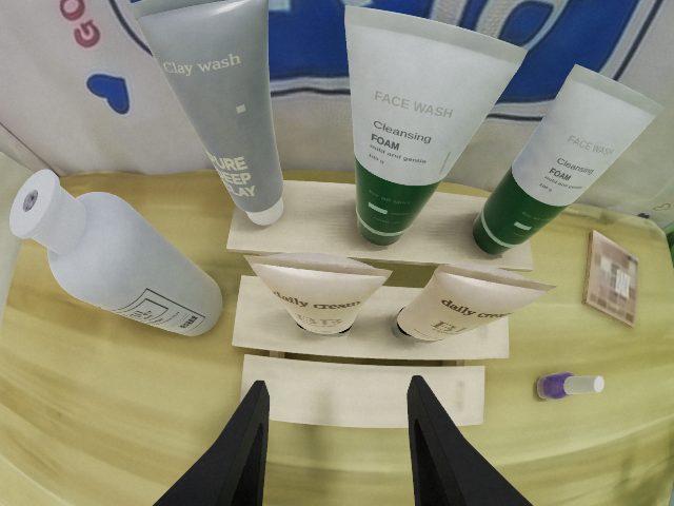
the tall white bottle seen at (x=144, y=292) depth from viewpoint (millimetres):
163
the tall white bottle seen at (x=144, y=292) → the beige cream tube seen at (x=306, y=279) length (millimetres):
120
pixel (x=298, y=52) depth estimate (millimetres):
186
